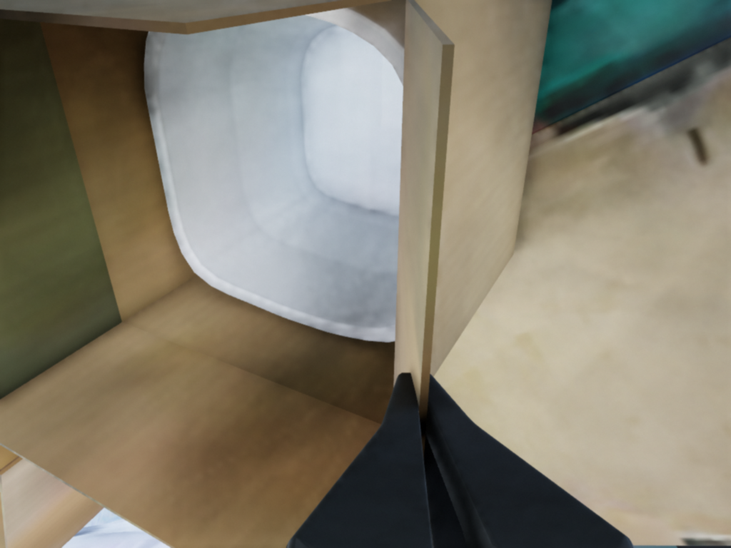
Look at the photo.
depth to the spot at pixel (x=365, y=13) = 8.7 in
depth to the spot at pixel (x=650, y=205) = 13.4 in
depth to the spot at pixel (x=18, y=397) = 10.5 in
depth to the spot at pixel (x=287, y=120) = 14.8 in
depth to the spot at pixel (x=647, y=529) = 17.9 in
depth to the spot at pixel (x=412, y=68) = 5.4 in
